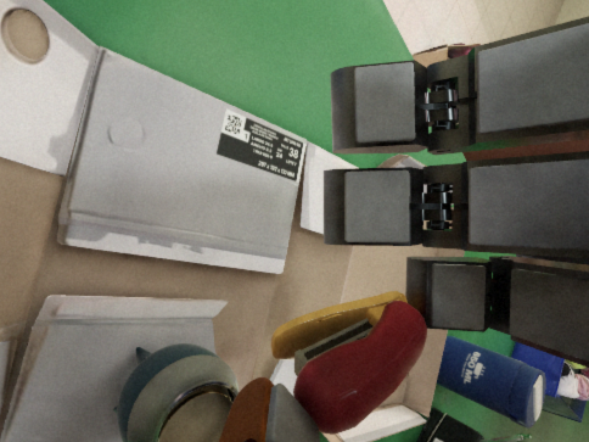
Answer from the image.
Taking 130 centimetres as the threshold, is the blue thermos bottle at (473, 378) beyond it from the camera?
No
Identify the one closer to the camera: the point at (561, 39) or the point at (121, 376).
The point at (561, 39)
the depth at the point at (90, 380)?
Roughly 26.0 centimetres
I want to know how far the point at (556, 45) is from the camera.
Roughly 10.4 centimetres
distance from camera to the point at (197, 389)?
Roughly 23.5 centimetres
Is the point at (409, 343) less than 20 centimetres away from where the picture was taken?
Yes
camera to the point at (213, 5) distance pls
Roughly 30.1 centimetres
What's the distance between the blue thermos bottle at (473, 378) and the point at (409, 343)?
Roughly 51.4 centimetres
